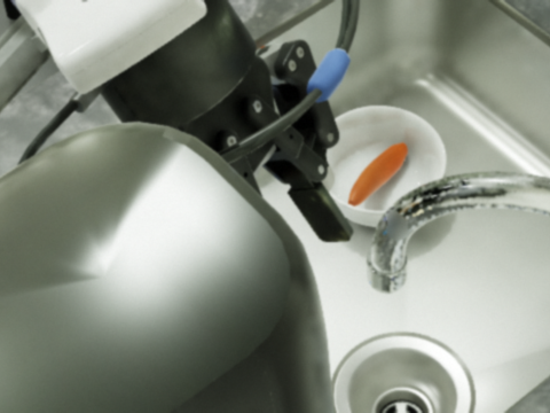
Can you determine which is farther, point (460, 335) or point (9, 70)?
point (460, 335)

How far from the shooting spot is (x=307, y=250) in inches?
46.78

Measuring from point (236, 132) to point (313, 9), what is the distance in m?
0.54

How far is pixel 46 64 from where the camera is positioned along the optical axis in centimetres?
130.6

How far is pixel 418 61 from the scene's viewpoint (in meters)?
1.29

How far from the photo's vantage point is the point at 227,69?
614mm

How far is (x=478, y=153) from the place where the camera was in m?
1.24

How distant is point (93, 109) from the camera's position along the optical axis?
1.11 metres

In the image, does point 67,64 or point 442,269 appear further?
point 442,269

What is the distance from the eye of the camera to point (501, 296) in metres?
1.15

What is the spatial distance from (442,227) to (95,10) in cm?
69.1

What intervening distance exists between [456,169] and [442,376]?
0.21 meters

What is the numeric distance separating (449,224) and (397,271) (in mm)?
464

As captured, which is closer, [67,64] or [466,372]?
[67,64]

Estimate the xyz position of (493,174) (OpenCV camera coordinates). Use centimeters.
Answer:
(10.9, -1.6, 67.0)

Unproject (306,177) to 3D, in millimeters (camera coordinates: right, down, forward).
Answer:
(16, -15, 693)

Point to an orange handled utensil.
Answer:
[359,195]

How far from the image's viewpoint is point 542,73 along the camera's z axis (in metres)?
1.16

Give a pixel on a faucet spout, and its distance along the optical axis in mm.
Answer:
(466,197), 672 mm
